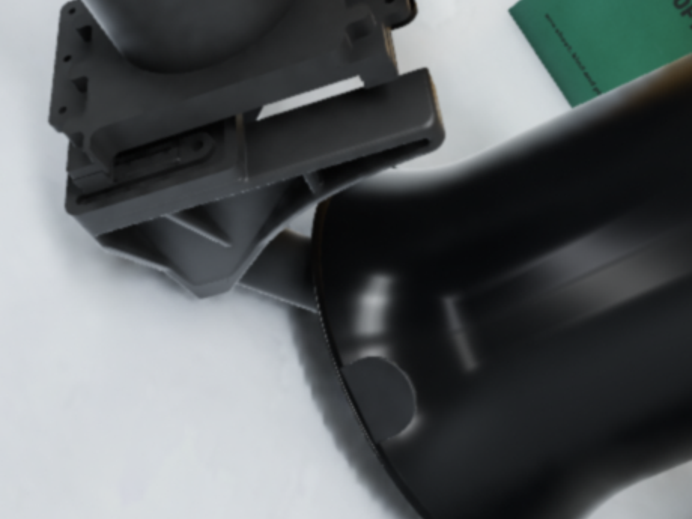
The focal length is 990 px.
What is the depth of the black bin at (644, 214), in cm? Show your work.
Real span ≈ 12.7 cm
Edges: (539, 123), (673, 467)
Span in the image = sqrt((673 - 539)^2 + (467 - 123)^2) = 369 px
Depth = focal length * real span / span in the image = 990 * 12.7 / 369 = 34.1 cm
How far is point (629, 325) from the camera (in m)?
0.312
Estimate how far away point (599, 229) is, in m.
0.318
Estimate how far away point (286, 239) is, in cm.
34.7
